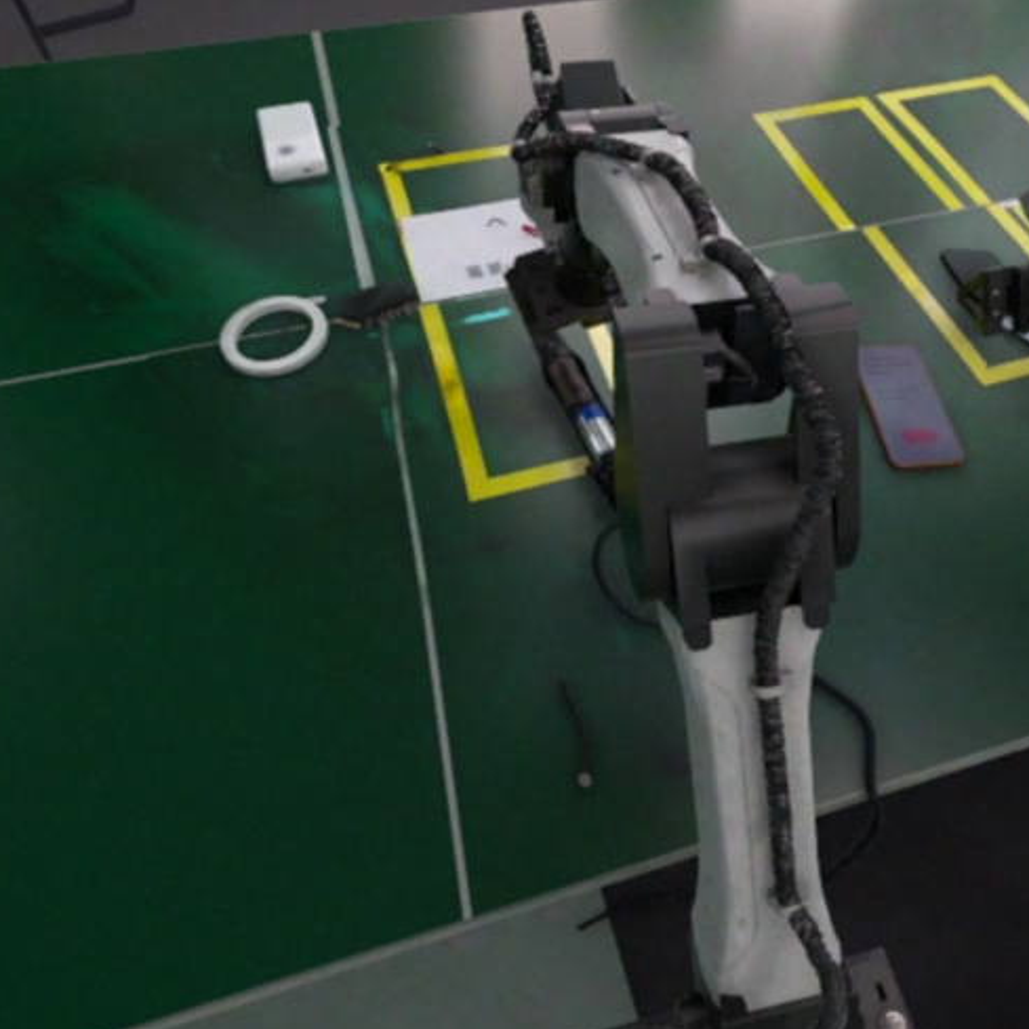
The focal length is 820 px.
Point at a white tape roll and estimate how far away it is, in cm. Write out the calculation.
Location: (255, 367)
Opposite edges: (220, 336), (325, 336)
Size in the image = 325 − 220 = 105 px
Physical size ≈ 10.6 cm
Distance from the camera = focal length × physical size ÷ size in the image = 820 × 10.6 ÷ 105 = 82.8 cm
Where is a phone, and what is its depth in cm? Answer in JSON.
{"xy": [908, 390], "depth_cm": 81.7}
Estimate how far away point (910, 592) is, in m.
0.691
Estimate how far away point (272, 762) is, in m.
0.595
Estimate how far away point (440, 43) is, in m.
1.239
